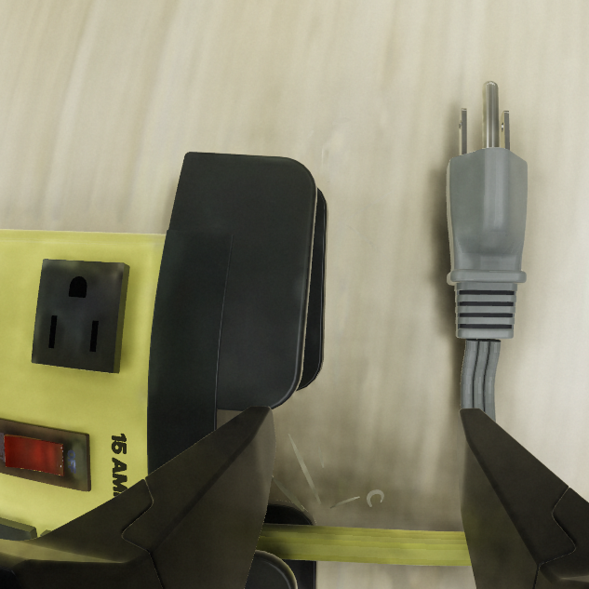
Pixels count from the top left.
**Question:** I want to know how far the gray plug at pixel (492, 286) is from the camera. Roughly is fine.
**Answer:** 15 centimetres

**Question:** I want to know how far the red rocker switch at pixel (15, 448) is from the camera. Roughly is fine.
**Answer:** 14 centimetres

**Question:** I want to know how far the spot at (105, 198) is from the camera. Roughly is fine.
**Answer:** 19 centimetres

